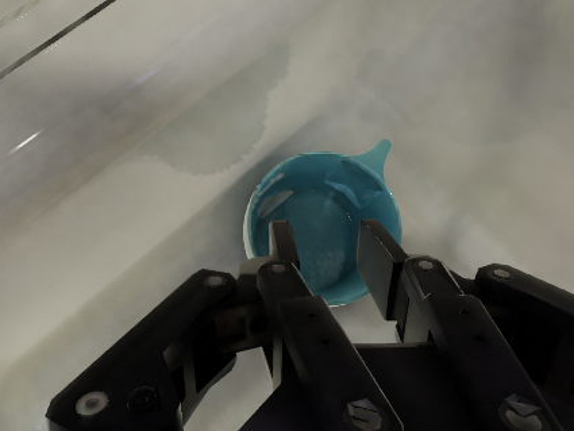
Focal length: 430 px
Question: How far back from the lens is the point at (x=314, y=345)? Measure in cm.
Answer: Roughly 8.7 cm.

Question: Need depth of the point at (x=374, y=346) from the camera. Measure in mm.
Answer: Close to 100 mm.

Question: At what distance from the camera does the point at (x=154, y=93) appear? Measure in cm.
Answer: About 14.8 cm.

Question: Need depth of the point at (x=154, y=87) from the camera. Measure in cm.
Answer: 14.7 cm from the camera.

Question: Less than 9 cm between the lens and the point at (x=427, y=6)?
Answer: No.

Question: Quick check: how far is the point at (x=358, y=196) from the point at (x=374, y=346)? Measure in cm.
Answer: Estimated: 22.5 cm.

